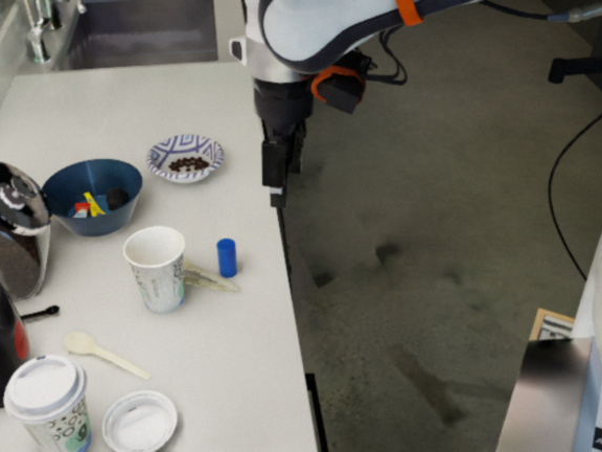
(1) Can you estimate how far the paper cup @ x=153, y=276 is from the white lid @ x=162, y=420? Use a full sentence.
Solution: A straight line from the white lid @ x=162, y=420 to the paper cup @ x=153, y=276 would be 0.20 metres long.
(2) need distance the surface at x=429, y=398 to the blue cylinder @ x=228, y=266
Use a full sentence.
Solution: A straight line from the surface at x=429, y=398 to the blue cylinder @ x=228, y=266 would be 1.11 metres long.
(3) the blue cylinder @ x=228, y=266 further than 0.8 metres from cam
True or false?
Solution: True.
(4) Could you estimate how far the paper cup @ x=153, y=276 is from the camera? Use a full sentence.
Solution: The estimated depth of the paper cup @ x=153, y=276 from the camera is 0.93 metres.
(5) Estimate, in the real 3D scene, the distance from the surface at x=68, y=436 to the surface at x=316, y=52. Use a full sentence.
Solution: The surface at x=68, y=436 and the surface at x=316, y=52 sit about 0.52 metres from each other.
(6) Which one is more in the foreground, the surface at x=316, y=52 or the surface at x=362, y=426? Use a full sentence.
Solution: Between the surface at x=316, y=52 and the surface at x=362, y=426, the lens is nearest to the surface at x=316, y=52.
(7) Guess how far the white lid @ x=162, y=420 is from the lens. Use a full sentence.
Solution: The white lid @ x=162, y=420 has a depth from the camera of 0.85 metres.
